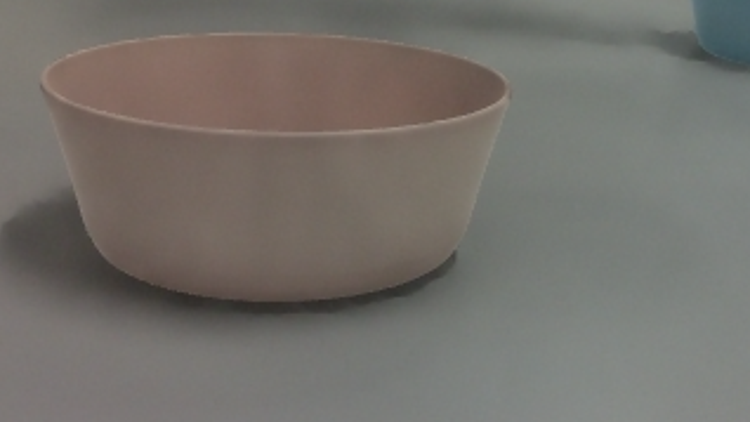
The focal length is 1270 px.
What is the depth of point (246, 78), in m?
0.381
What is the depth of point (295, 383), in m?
0.261
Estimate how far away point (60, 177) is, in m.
0.385
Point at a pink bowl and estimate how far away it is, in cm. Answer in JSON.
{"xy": [345, 213], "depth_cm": 28.8}
